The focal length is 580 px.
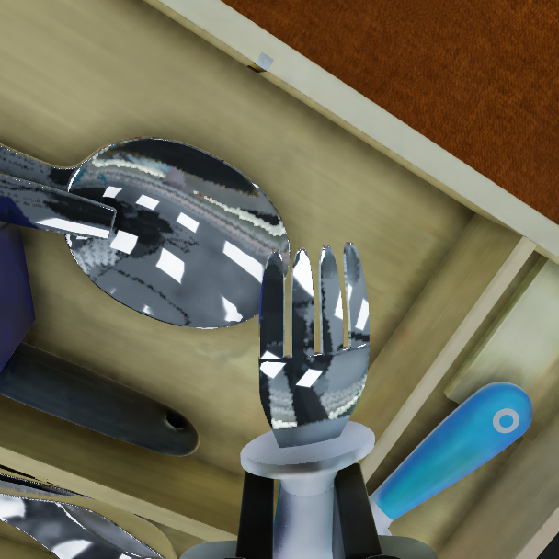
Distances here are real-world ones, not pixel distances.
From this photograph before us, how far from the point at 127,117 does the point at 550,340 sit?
18.0 cm

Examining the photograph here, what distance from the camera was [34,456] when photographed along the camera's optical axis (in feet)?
0.612

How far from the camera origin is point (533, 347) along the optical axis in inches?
9.05

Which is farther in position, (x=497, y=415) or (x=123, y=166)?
(x=497, y=415)

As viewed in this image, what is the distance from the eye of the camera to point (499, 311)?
228 millimetres

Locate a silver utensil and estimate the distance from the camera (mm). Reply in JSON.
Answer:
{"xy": [34, 200], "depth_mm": 177}

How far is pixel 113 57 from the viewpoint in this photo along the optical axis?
0.181 metres

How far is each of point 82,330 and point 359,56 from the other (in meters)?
0.200

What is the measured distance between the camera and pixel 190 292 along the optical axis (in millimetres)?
202

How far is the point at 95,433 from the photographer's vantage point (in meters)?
0.213

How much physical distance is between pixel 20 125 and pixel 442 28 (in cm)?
22.2

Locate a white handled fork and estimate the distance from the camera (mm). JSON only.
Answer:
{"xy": [320, 432], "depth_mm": 133}

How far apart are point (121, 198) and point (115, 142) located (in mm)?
21

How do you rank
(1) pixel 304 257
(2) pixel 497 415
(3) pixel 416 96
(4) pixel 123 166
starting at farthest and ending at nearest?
(3) pixel 416 96 → (2) pixel 497 415 → (4) pixel 123 166 → (1) pixel 304 257

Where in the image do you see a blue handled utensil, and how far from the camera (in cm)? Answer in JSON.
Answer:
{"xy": [465, 438], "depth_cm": 22.4}

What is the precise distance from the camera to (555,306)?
0.738 ft

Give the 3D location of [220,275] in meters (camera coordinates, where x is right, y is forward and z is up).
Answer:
(-0.021, 0.201, 0.001)

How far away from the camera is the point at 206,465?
0.763 feet

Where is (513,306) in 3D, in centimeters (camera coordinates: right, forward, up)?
(9.0, 22.3, -1.0)

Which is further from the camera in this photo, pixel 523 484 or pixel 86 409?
pixel 523 484
